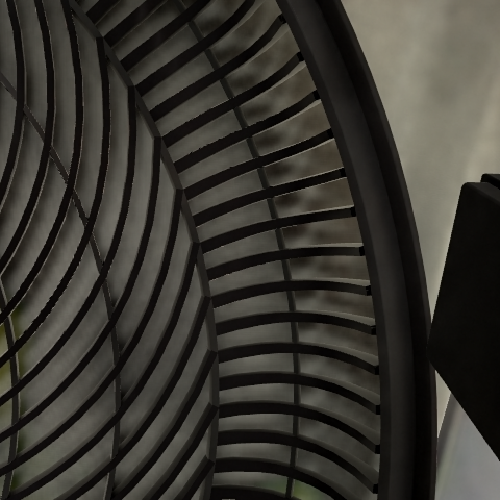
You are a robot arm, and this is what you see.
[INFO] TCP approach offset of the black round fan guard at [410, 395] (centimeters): 6.1
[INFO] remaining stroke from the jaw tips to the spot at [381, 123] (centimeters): 7.8
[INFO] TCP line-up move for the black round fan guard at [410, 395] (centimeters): 6.3 to the right, then 6.5 down
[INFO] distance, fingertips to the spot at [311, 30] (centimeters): 10.2
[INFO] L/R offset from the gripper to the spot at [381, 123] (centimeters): 5.1 to the right
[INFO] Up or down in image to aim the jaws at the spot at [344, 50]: up
